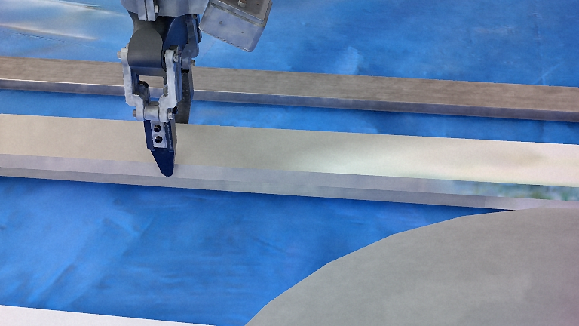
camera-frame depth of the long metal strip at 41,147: 79 cm
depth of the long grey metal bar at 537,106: 86 cm
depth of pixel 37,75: 91 cm
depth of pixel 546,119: 86 cm
